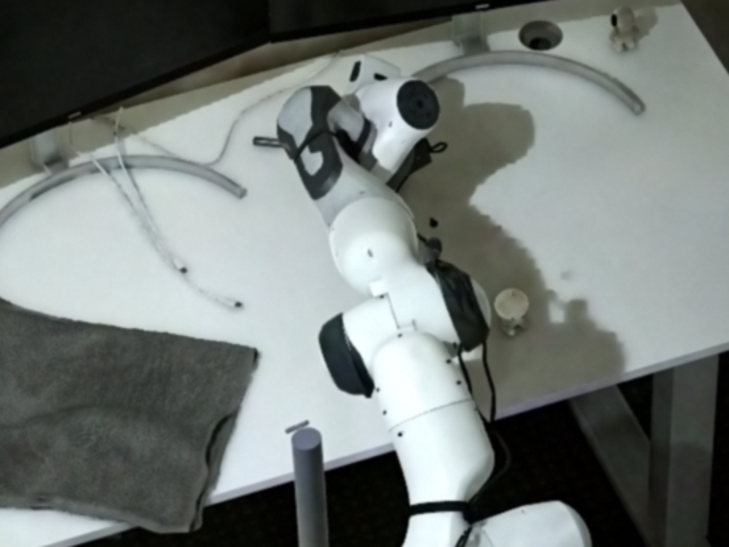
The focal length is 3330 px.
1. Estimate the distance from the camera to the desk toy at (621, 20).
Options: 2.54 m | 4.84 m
4.84 m
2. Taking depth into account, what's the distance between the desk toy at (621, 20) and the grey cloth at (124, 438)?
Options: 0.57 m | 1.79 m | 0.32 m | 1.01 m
1.01 m
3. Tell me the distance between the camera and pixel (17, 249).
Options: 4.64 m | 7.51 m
4.64 m
